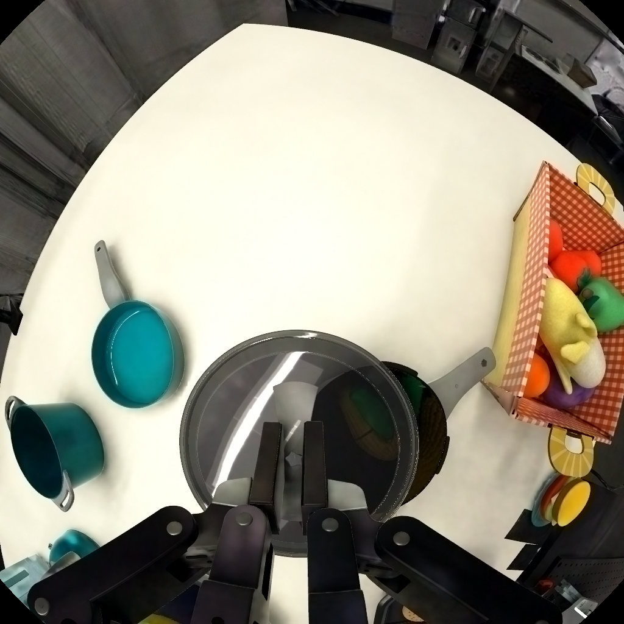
From the tips of the fingers, how far forward along the approach axis is the yellow plush banana at (577, 350)? Report lengths in inches.

2.4 in.

From the tips of the fingers, how far forward along the approach axis is the blue frying pan at (145, 364)? Report lengths in inches.

6.1 in.

From the tips of the fingers, how far forward along the approach axis is the teal pot at (44, 445)? Report lengths in inches.

3.0 in.

Is the teal pot at (44, 445) located on the left relative to the gripper in this image? Write 1 for yes and 0 for no.

1

